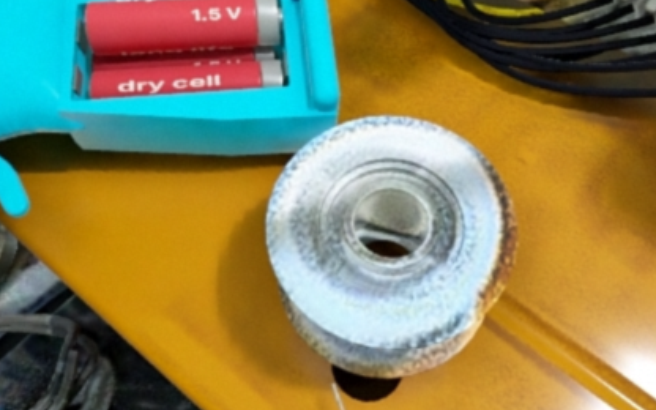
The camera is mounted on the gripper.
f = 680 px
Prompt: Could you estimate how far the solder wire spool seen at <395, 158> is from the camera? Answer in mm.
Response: 157 millimetres from the camera.

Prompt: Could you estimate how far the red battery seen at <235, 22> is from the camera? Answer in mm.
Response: 177 millimetres from the camera.

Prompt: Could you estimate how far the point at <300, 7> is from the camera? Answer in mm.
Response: 183 millimetres from the camera.

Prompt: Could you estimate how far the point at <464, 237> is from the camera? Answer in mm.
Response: 148 millimetres from the camera.

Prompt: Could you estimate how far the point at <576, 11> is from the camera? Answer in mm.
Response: 186 millimetres from the camera.

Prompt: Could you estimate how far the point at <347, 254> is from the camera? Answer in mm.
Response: 151 millimetres from the camera.

